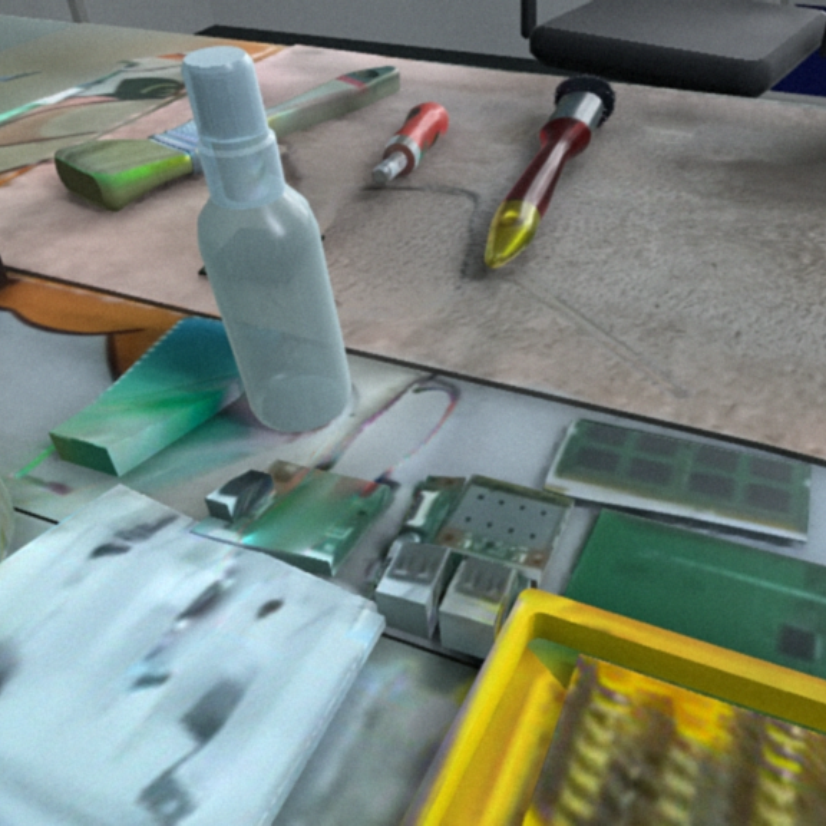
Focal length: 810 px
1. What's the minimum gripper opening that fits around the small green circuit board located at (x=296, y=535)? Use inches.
1.6
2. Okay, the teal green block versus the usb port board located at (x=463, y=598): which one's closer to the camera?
usb port board
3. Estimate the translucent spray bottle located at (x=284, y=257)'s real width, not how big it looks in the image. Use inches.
1.2
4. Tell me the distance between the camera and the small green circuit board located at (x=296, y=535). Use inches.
8.2
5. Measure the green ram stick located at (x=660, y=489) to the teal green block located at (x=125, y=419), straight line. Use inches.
6.2
